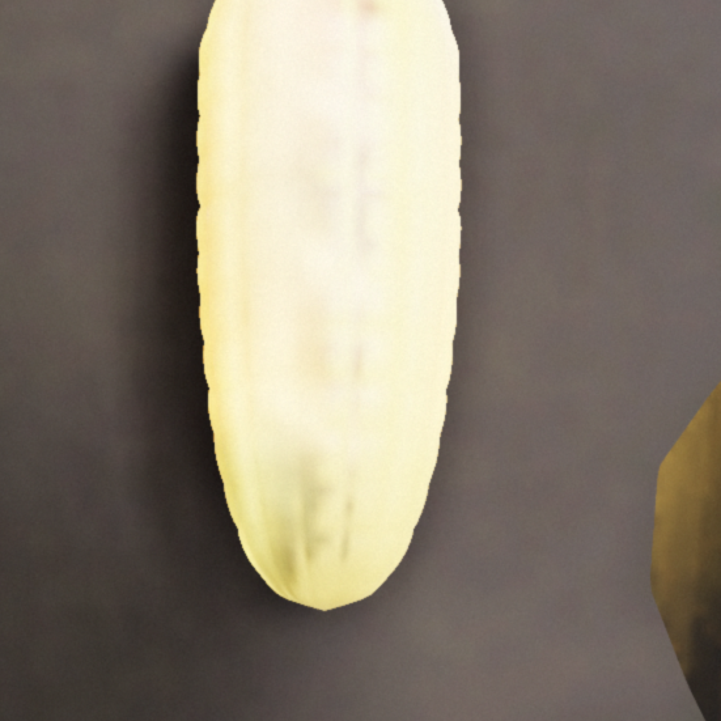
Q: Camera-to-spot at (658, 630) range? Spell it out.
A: One hundred seventy millimetres
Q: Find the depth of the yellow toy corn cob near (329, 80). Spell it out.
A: One hundred forty-one millimetres
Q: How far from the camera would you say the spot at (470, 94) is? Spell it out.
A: One hundred seventy-five millimetres
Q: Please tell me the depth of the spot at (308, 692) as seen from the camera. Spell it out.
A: One hundred seventy-one millimetres
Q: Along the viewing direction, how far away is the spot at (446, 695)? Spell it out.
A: One hundred seventy millimetres
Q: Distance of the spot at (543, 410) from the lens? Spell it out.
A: One hundred seventy-two millimetres
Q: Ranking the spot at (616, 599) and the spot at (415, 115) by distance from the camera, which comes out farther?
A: The spot at (616, 599)
